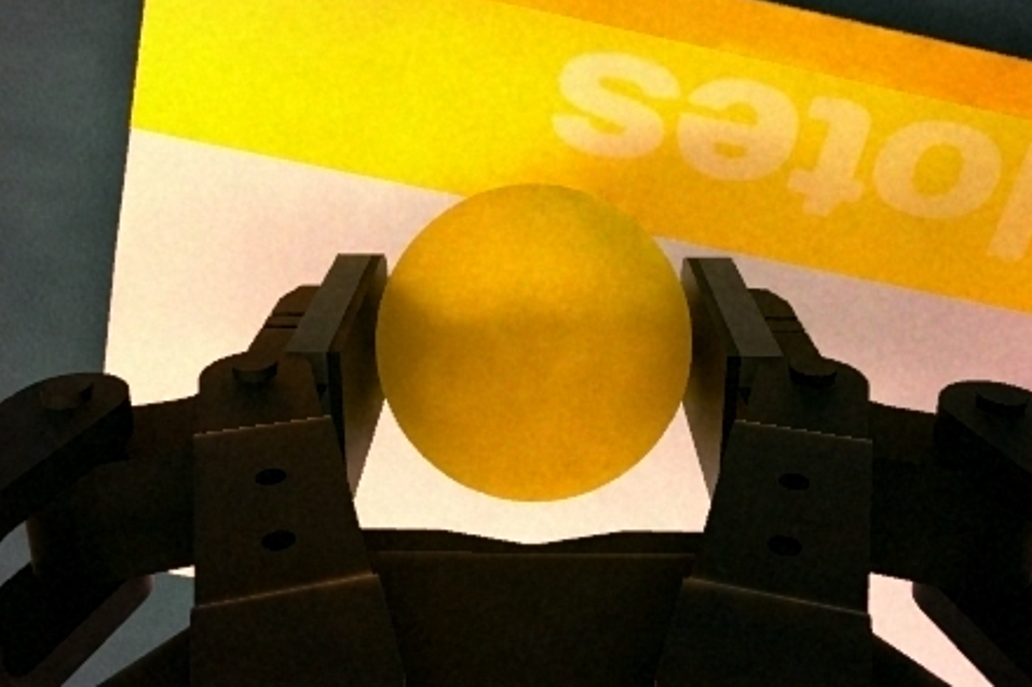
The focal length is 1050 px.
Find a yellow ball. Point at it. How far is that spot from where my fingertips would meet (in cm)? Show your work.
Where the fingertips would meet: at (533, 327), depth ≈ 15.5 cm
Yellow ball: at (571, 324), depth ≈ 13.1 cm
Forward = object depth − fingertip depth = 13.1 − 15.5 = -2.4 cm
Right of the fingertips ≈ 0.5 cm
Down from the fingertips ≈ -0.3 cm
Total distance = √(forward² + right² + down²) = √((-2.4)² + 0.5² + (-0.3)²) = 2.5 cm
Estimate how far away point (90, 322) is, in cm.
21.7
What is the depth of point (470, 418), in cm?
13.3
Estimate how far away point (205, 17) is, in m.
0.19
